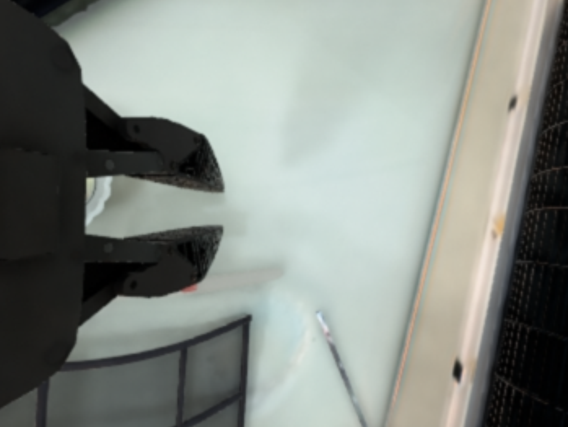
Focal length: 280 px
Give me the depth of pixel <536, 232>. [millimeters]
240 mm
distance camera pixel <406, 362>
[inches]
10.6 in
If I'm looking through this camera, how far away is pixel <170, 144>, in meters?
0.129 m
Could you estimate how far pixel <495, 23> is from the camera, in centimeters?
29.0 cm
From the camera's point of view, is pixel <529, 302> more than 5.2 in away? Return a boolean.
True
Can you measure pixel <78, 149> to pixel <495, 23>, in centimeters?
41.9 cm
